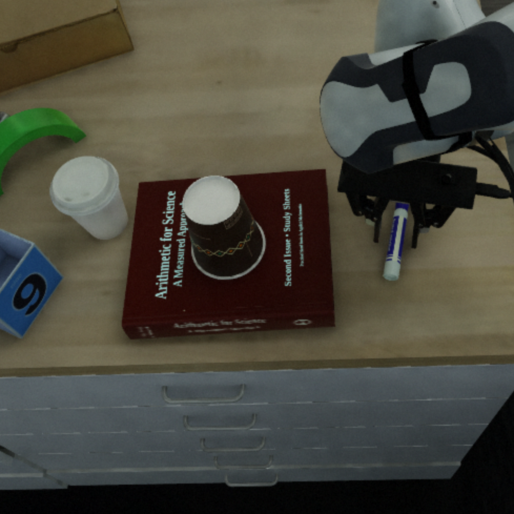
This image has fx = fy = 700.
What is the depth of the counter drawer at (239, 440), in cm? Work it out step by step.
Real size ≈ 79.0 cm
Opposite edges: (2, 445), (480, 435)
Apparent size = sqrt((480 - 2)^2 + (445 - 435)^2) = 478 px
Distance from the camera = focal length * real size / apparent size = 700 * 79.0 / 478 = 115.7 cm
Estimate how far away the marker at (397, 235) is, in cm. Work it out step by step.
Real size ≈ 9.3 cm
Opposite edges: (390, 280), (402, 208)
Apparent size = sqrt((402 - 390)^2 + (280 - 208)^2) = 73 px
Distance from the camera = focal length * real size / apparent size = 700 * 9.3 / 73 = 89.2 cm
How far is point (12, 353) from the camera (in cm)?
82.7
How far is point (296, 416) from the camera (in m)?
1.019
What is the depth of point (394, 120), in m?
0.502
